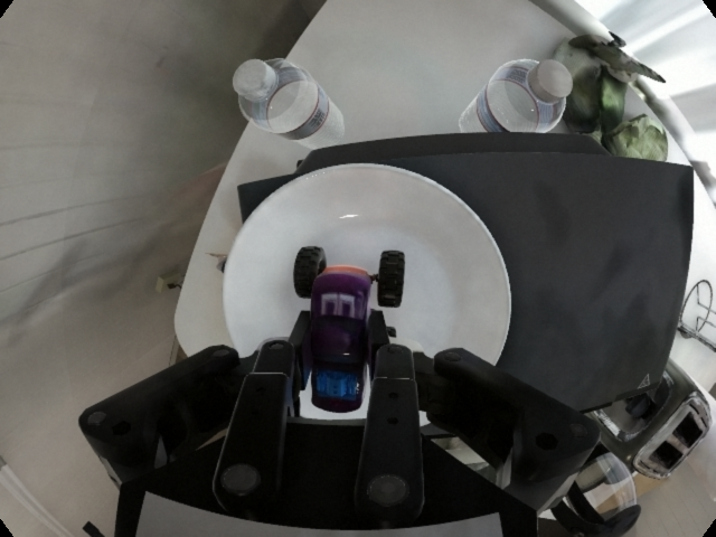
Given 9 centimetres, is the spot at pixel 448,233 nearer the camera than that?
no
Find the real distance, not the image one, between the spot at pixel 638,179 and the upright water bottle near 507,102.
10.9 centimetres
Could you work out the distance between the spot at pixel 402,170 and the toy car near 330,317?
7.7 centimetres
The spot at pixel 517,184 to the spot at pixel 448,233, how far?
5.2 centimetres
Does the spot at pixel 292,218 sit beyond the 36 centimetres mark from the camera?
no
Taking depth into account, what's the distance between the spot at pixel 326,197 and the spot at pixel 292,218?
2.3 centimetres
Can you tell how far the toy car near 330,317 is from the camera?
12.2 centimetres
